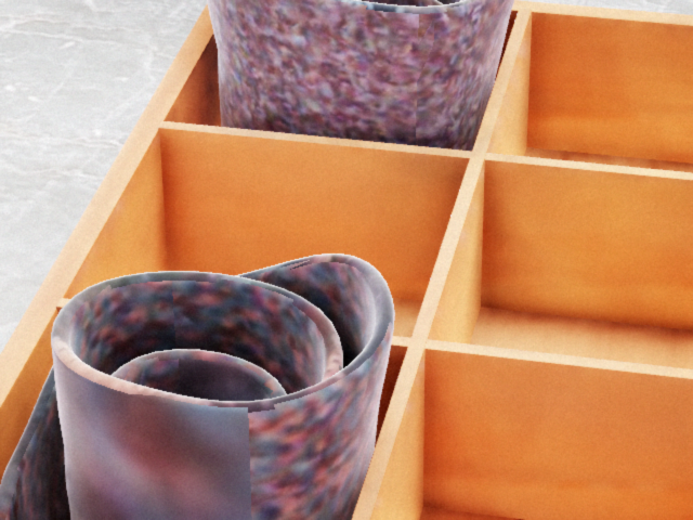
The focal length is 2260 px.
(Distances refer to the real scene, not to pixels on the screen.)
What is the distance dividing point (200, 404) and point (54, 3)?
34.8cm

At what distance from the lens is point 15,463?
46.3 centimetres

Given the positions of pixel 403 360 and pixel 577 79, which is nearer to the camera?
pixel 403 360

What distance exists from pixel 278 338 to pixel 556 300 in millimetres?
118

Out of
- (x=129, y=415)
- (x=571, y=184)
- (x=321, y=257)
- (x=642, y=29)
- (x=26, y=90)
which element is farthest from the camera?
(x=26, y=90)

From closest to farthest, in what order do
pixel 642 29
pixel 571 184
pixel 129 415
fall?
pixel 129 415 < pixel 571 184 < pixel 642 29

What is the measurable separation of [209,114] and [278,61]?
0.052 m

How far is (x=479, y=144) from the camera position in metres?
0.564

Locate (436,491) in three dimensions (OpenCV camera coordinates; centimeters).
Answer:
(2.0, 5.2, 51.0)

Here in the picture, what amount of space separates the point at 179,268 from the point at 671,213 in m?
0.131

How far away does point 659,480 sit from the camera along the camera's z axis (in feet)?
1.626

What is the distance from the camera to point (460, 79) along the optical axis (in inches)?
22.54

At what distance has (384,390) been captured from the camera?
498 mm

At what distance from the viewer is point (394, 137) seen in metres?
0.575

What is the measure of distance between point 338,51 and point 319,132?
0.083ft

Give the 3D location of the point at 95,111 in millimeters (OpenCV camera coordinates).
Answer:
(-76, -45, 683)

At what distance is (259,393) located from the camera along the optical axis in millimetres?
471

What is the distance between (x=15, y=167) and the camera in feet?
2.148

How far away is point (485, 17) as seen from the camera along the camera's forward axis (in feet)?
1.866

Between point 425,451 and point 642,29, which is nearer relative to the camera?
point 425,451

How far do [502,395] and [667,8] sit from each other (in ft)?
0.915

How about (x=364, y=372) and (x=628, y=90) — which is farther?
(x=628, y=90)

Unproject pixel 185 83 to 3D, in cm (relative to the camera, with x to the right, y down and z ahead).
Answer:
(-4.2, -4.6, 59.4)
